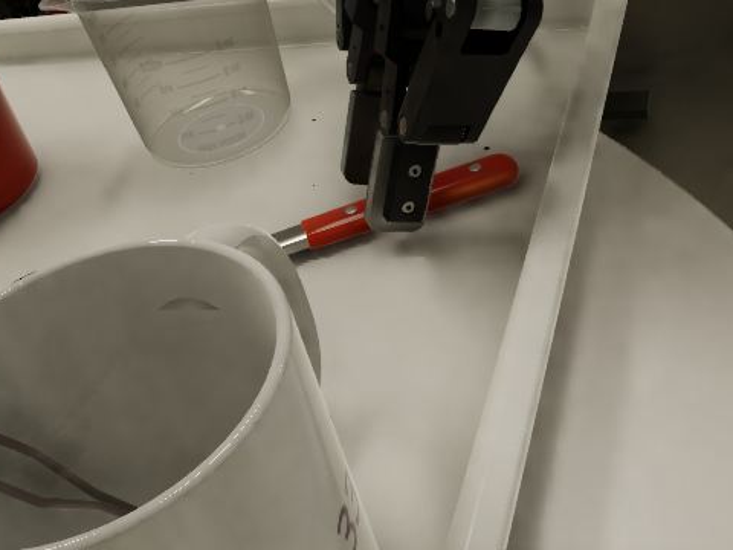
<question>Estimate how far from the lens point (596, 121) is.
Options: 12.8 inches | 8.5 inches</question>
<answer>12.8 inches</answer>
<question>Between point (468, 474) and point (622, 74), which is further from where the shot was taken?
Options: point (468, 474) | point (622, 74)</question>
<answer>point (622, 74)</answer>
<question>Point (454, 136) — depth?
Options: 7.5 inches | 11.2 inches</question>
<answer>11.2 inches</answer>
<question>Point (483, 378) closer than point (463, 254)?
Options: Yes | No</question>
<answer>Yes</answer>
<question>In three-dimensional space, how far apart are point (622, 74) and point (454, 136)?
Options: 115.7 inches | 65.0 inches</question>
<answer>65.0 inches</answer>
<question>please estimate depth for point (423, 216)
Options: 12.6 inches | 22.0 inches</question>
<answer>12.6 inches</answer>
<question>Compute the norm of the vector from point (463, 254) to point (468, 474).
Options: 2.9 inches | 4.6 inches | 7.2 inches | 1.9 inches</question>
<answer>4.6 inches</answer>
